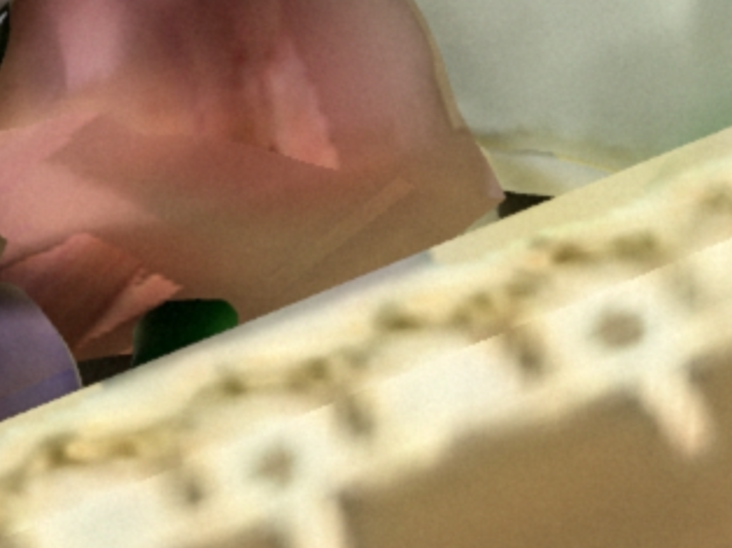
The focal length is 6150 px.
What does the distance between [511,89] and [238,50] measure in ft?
0.118

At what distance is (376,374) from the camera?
0.424 meters

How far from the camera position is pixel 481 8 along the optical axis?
1.651 ft

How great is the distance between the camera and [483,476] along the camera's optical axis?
0.435 m

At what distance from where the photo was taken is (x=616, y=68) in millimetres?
499

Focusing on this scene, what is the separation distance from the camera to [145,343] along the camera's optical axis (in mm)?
493

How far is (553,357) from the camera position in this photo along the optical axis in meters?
0.432

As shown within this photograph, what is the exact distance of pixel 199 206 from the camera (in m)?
0.481

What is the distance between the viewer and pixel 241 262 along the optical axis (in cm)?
49.0

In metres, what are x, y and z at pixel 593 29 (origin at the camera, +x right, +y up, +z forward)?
(0.018, 0.020, 0.499)

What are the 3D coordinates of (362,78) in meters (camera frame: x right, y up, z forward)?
(0.000, 0.015, 0.478)

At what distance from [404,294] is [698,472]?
32 millimetres

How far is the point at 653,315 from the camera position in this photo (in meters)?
0.435

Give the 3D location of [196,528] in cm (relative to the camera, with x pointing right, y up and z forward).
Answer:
(-1.2, -1.7, 42.4)
